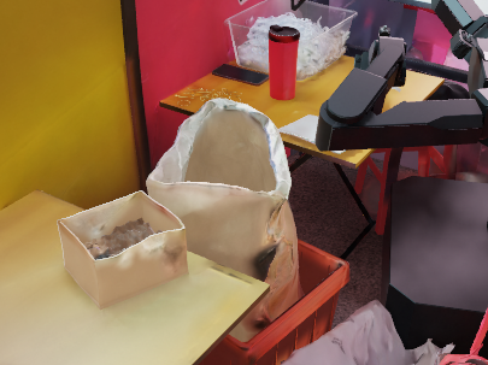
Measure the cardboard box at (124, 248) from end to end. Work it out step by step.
True size ≈ 24.4 cm
Opposite edges: (65, 269), (184, 227)
Size in pixels = √((184 - 65)² + (269 - 227)²) = 126 px
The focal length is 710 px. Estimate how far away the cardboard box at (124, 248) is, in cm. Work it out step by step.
Distance = focal length · true size / size in pixels = 710 · 24.4 / 126 = 137.5 cm
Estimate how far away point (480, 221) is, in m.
1.993
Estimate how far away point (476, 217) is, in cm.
200.8
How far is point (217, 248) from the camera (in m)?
1.428
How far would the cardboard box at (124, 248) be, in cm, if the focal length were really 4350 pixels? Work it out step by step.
Distance = focal length · true size / size in pixels = 4350 · 24.4 / 126 = 842.4 cm
